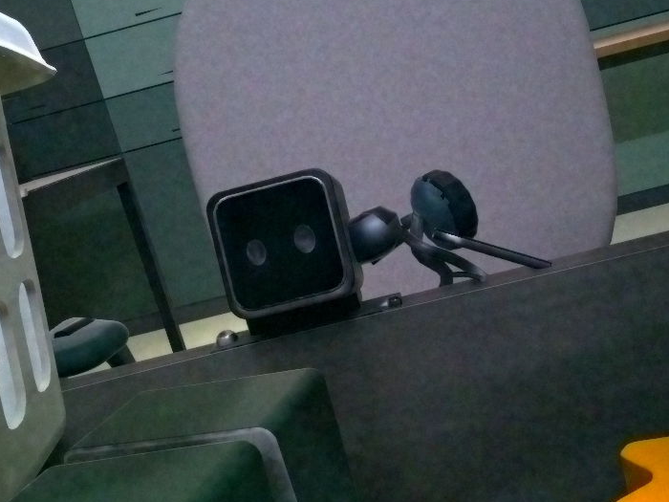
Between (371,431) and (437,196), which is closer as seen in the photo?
(371,431)

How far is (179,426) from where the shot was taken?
0.418 ft

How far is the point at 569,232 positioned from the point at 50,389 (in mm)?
739

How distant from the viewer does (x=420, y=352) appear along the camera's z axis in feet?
0.79

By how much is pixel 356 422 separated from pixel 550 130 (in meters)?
0.73

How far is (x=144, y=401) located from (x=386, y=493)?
0.174 feet

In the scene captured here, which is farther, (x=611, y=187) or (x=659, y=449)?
(x=611, y=187)

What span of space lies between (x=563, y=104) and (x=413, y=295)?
2.096ft

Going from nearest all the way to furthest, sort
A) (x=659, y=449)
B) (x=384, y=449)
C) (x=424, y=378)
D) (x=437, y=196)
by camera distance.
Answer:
(x=659, y=449) → (x=384, y=449) → (x=424, y=378) → (x=437, y=196)

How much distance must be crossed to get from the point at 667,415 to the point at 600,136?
765 mm

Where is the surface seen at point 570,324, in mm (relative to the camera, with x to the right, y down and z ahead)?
(66, 20, 229)

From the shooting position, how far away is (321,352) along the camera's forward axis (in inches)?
10.45

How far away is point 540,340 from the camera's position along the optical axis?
223 millimetres

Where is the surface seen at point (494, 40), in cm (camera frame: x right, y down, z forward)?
(16.8, -22.1, 88.0)

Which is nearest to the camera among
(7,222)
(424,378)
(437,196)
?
(424,378)

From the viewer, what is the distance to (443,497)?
15.8 centimetres

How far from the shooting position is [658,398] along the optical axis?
0.17 metres

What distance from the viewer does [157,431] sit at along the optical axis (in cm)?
12.8

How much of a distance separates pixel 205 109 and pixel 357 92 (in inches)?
6.53

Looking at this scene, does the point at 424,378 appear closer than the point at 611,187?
Yes

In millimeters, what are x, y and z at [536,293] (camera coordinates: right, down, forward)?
(65, 13, 263)

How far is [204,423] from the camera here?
0.414ft

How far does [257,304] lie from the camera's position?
0.957 ft
